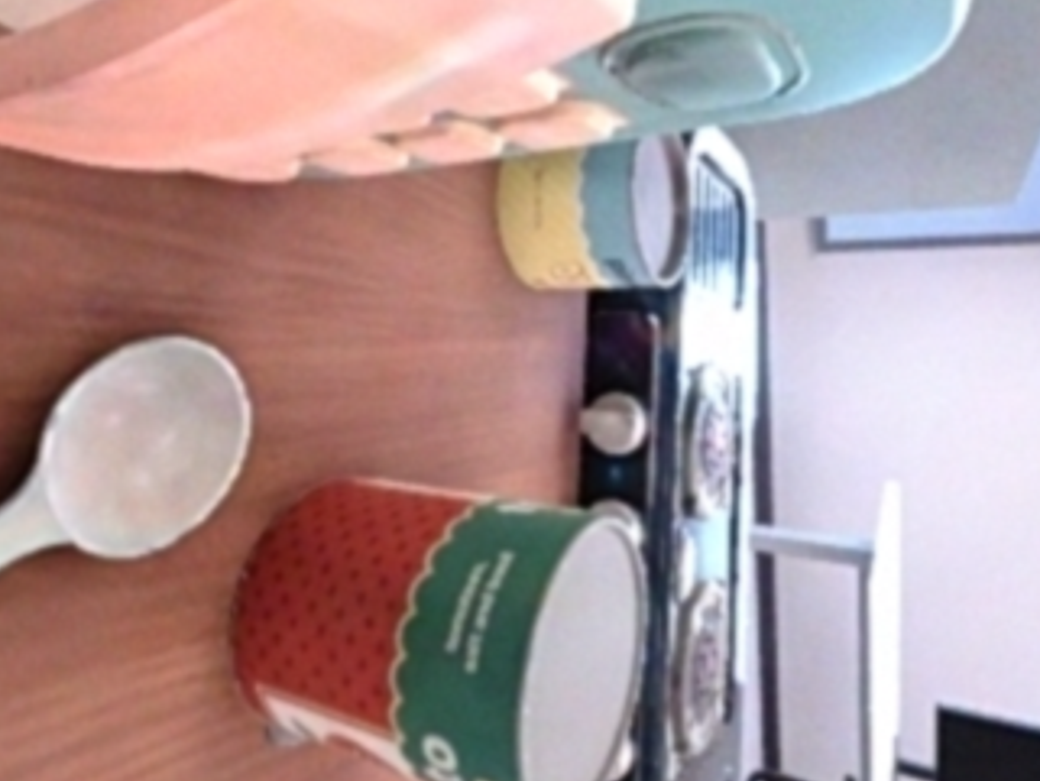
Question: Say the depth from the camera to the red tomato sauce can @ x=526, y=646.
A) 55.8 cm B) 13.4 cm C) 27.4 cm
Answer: B)

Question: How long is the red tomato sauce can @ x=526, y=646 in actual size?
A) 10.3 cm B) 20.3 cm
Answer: A)

